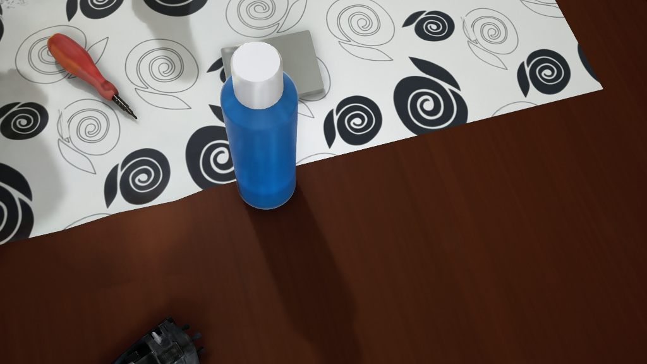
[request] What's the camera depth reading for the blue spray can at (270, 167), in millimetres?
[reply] Along the camera's viewing axis, the blue spray can at (270, 167) is 432 mm out.
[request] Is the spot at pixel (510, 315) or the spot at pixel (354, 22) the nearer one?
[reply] In this photo, of the spot at pixel (510, 315) and the spot at pixel (354, 22), the one closer to the camera is the spot at pixel (510, 315).
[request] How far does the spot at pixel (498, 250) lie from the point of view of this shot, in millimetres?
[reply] The spot at pixel (498, 250) has a depth from the camera of 514 mm.
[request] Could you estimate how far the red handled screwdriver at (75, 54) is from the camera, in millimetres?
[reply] The camera is separated from the red handled screwdriver at (75, 54) by 535 mm.
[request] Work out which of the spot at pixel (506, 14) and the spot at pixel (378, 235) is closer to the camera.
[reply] Of the spot at pixel (506, 14) and the spot at pixel (378, 235), the one in front from the camera's view is the spot at pixel (378, 235).
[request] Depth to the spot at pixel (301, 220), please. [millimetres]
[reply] The scene depth at the spot at pixel (301, 220) is 514 mm.
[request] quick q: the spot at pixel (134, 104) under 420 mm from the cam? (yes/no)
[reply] No
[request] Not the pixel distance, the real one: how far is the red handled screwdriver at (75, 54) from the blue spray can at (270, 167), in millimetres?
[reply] A string stretched from the red handled screwdriver at (75, 54) to the blue spray can at (270, 167) would measure 239 mm.
